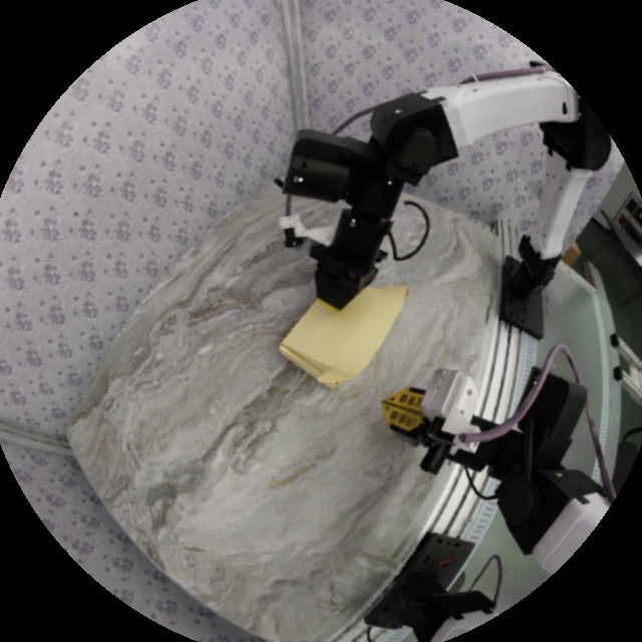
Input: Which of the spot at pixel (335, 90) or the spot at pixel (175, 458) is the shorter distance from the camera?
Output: The spot at pixel (175, 458)
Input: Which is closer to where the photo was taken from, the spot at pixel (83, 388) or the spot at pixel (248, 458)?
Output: The spot at pixel (248, 458)
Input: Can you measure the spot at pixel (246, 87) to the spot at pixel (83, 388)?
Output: Roughly 89.1 cm
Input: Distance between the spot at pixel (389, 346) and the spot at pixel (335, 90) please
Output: Roughly 76.2 cm
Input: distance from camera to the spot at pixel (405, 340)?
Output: Roughly 38.9 cm
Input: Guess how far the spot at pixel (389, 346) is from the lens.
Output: Roughly 38.6 cm
